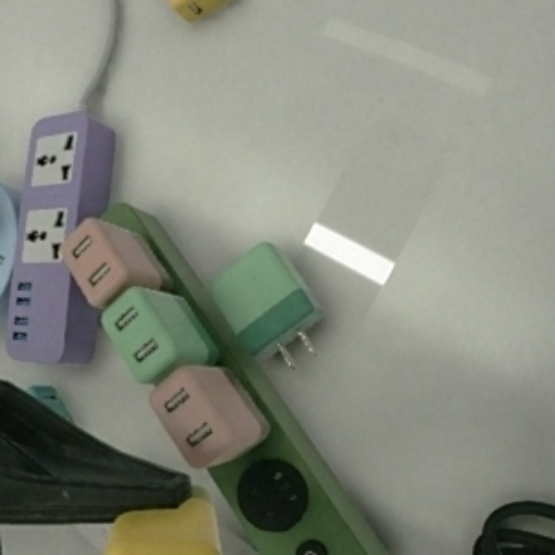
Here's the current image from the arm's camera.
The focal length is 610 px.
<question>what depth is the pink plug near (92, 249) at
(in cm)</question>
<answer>Roughly 27.7 cm from the viewpoint.</answer>
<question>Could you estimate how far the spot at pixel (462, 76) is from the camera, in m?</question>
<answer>Maybe 0.307 m.</answer>
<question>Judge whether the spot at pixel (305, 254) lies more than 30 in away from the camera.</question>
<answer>no</answer>
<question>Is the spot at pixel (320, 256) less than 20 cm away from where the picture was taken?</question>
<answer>no</answer>
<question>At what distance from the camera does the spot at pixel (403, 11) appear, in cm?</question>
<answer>The depth is 32.3 cm.</answer>
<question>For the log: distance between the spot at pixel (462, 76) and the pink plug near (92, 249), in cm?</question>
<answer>I get 21.4 cm.</answer>
